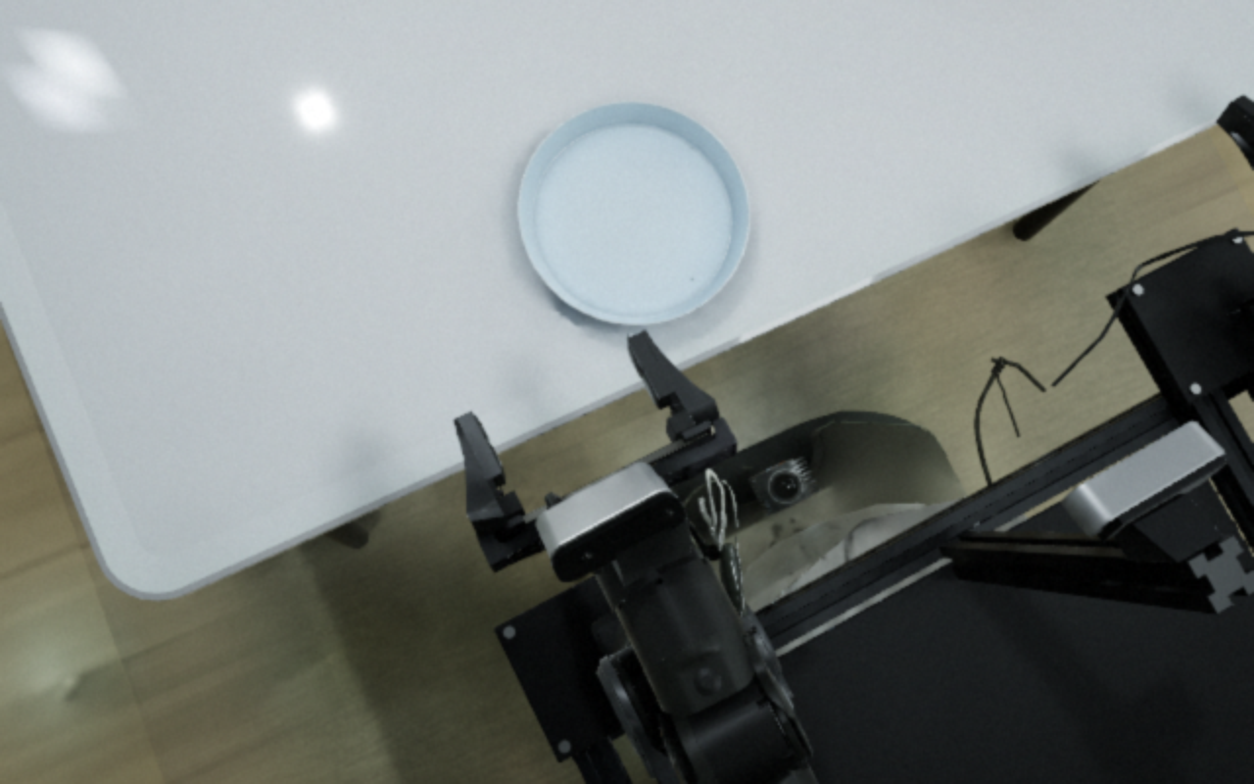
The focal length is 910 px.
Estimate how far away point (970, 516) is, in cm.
77.7
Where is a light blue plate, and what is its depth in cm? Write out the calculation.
Pixel: (669, 247)
Edge pixels: (551, 131), (715, 295)
Size in pixels = √((715 − 551)² + (295 − 131)²) = 232 px
Real size ≈ 18.0 cm
Distance = focal length × real size ÷ size in pixels = 910 × 18.0 ÷ 232 = 70.6 cm
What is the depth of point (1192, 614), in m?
0.766
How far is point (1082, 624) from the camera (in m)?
0.759
